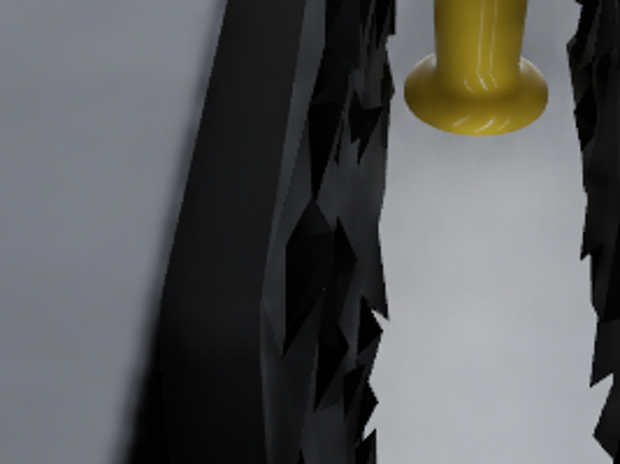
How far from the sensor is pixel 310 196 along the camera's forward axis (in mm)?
49

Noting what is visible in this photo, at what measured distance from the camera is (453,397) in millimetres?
121

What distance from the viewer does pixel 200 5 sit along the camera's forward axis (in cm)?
5.2

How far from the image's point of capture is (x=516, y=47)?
0.09 m

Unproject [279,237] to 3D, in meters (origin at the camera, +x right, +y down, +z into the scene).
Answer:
(-0.001, 0.000, 0.045)

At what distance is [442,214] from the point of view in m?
0.12

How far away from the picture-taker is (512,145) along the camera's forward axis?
0.11 meters

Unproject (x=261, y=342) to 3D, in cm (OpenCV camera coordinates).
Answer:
(-0.1, 0.2, 4.2)

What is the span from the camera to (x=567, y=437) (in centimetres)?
12.1

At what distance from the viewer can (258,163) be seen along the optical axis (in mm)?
46

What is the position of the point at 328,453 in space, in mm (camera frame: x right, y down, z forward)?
(0, 6, 55)

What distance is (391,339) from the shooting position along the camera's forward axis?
120 mm
